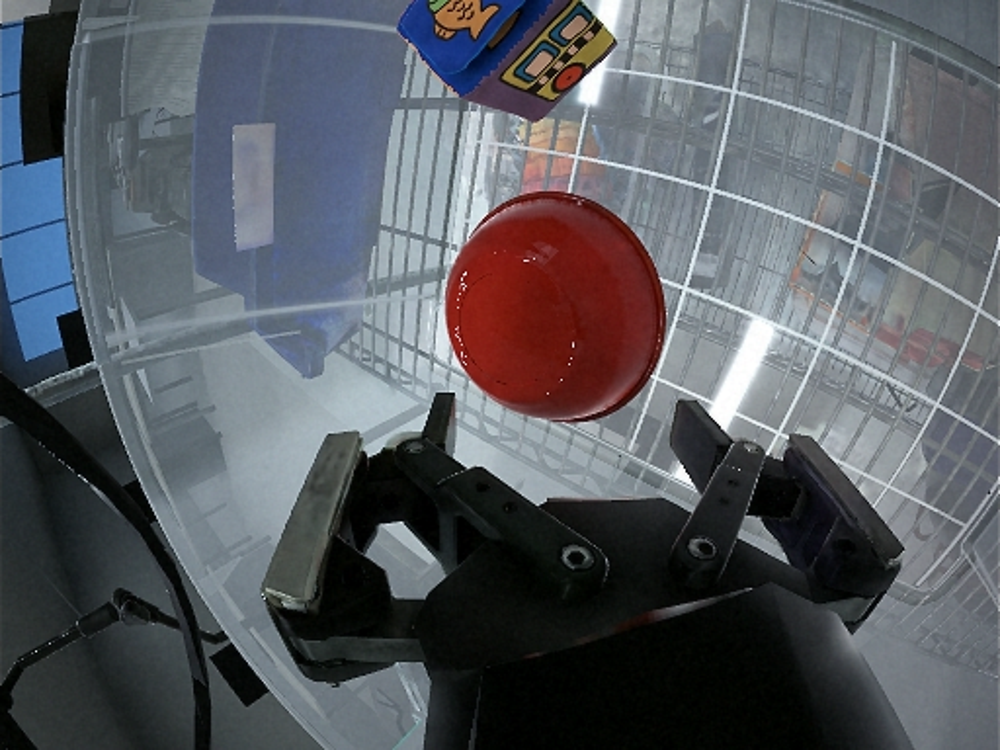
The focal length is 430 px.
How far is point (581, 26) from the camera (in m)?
0.159
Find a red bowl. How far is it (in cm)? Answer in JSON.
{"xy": [520, 333], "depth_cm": 23.8}
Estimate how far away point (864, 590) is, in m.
0.064
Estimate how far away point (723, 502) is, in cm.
8.8
